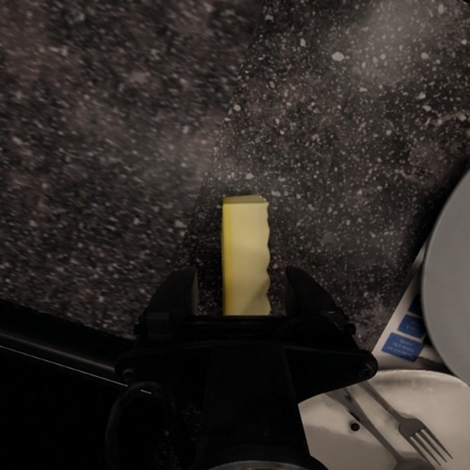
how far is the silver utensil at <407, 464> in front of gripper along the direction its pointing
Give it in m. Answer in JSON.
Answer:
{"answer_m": 0.023}
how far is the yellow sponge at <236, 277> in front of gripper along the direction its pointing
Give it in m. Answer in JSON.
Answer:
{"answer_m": 0.006}
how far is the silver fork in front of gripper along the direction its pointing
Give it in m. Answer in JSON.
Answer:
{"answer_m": 0.028}
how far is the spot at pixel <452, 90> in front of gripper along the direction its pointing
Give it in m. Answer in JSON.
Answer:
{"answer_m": 0.078}
